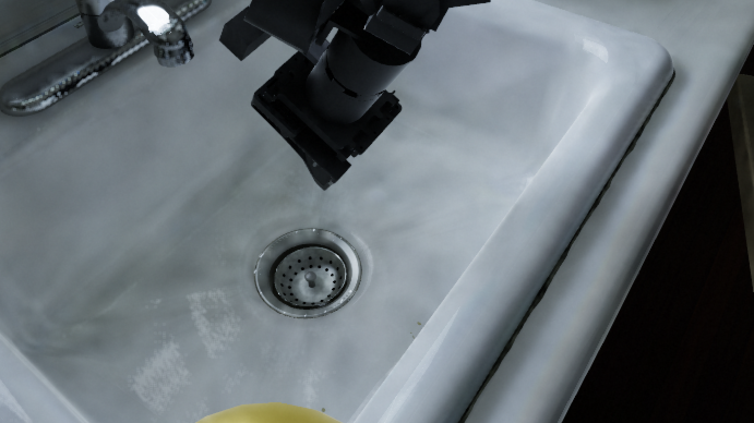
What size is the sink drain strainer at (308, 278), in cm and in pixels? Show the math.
Real size ≈ 8.0 cm
Edge pixels: (273, 278), (346, 278)
Size in the image = 346 - 273 = 73 px
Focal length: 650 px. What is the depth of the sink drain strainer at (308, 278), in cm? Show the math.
Distance from the camera = focal length × real size / size in the image = 650 × 8.0 / 73 = 71.2 cm
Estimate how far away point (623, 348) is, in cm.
138.1
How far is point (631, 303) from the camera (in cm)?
146.0
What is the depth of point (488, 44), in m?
0.723
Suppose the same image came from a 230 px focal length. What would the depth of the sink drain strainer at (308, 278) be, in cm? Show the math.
Distance from the camera = focal length × real size / size in the image = 230 × 8.0 / 73 = 25.2 cm
